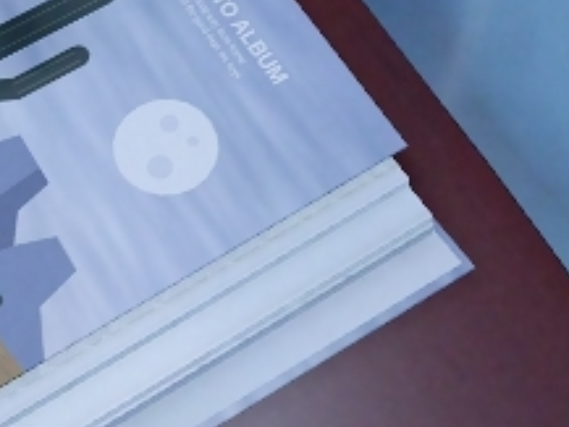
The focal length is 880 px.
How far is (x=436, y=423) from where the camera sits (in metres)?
0.255

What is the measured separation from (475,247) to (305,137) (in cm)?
6.1

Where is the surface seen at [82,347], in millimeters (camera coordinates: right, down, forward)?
(-57, 37, 245)

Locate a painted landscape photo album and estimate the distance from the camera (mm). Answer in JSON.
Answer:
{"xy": [32, 166], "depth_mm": 255}

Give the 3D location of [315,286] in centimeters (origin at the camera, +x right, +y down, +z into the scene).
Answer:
(0.8, 2.1, 26.0)

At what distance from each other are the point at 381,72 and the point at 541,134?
69mm

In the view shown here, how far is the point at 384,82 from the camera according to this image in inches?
11.96

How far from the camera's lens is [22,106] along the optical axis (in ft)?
0.857

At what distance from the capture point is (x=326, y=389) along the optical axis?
25.8 centimetres

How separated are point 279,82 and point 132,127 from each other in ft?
0.156

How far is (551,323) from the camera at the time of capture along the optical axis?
0.269m

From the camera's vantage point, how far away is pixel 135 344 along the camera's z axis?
0.247m

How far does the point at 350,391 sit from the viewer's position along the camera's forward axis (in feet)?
0.846

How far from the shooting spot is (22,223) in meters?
0.249
